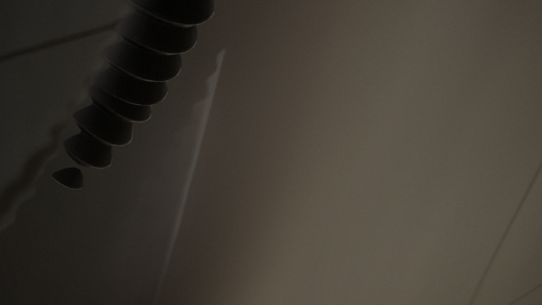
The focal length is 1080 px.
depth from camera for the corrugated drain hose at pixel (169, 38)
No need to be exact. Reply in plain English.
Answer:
Maybe 29 cm.
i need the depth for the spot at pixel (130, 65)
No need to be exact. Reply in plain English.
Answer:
29 cm or so.
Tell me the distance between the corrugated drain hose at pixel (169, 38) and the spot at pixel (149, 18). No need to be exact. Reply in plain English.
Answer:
I get 1 cm.
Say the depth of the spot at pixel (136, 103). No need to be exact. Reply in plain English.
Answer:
Around 29 cm.
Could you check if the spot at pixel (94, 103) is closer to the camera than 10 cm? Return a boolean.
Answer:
False
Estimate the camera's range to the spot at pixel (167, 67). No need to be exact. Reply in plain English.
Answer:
Maybe 30 cm.
